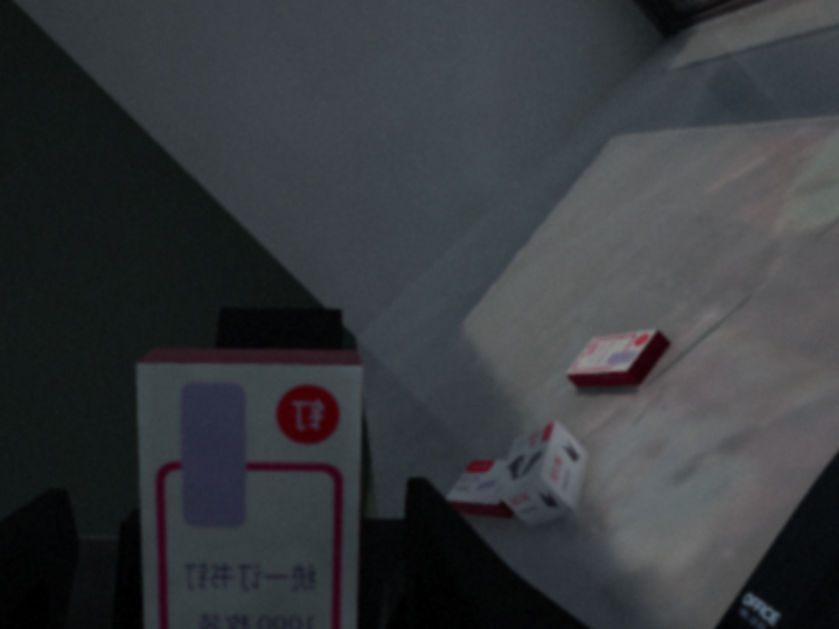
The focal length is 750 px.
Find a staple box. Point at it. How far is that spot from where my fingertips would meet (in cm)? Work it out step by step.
Where the fingertips would meet: at (238, 514), depth ≈ 12.3 cm
Staple box: at (283, 571), depth ≈ 13.1 cm
Forward = object depth - fingertip depth = 13.1 - 12.3 = 0.8 cm
Right of the fingertips ≈ 0.7 cm
Down from the fingertips ≈ 1.2 cm
Distance = √(forward² + right² + down²) = √(0.8² + 0.7² + 1.2²) = 1.6 cm
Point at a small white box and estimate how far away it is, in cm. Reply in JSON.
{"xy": [526, 484], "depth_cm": 44.3}
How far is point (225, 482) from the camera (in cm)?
12.8
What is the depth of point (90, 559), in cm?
34.9
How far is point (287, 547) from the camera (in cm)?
13.0
